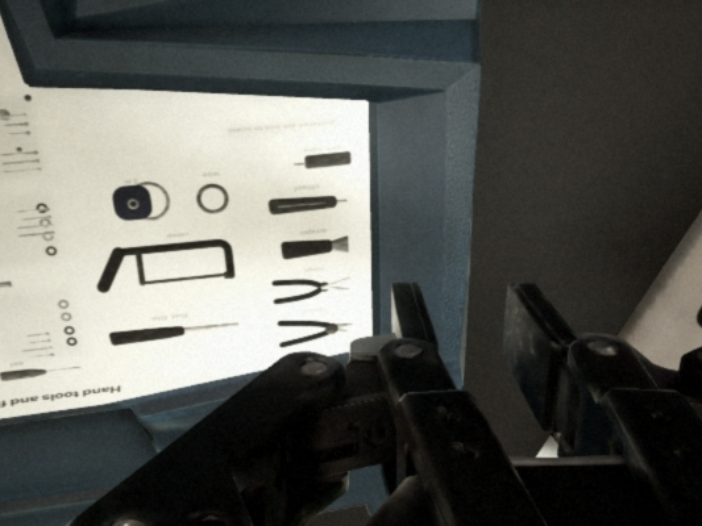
the surface at [24, 145] distance from viewpoint	8 inches
depth of the surface at [678, 200]	14 inches
farther from camera (the surface at [199, 357] vs the surface at [586, 313])	The surface at [586, 313]
range to the surface at [602, 437]	4 inches
